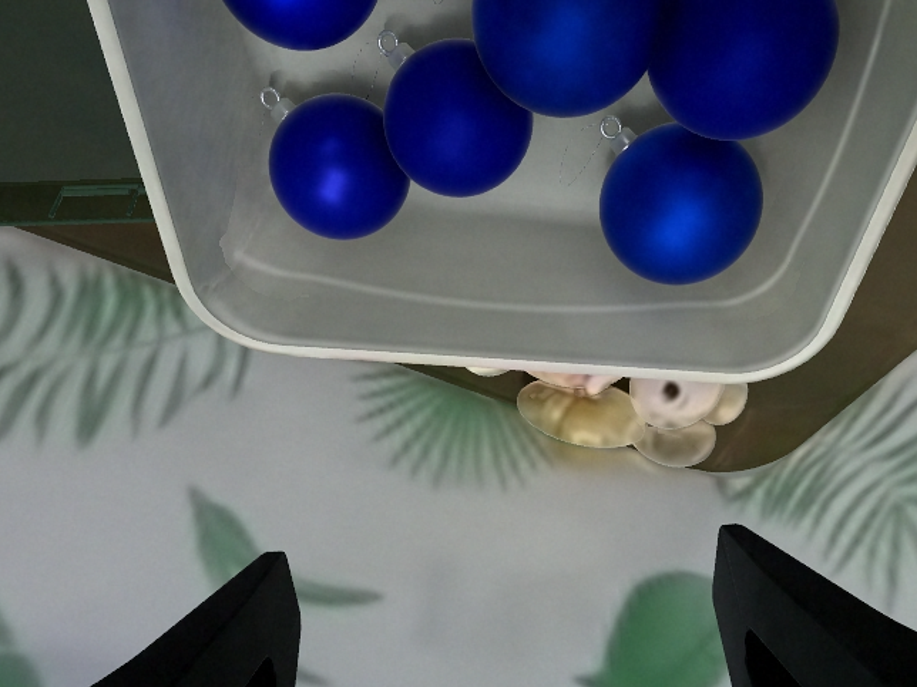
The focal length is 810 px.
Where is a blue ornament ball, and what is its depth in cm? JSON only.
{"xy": [426, 114], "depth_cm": 24.8}
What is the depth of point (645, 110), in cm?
29.0
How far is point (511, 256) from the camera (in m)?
0.32
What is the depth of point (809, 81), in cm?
22.9
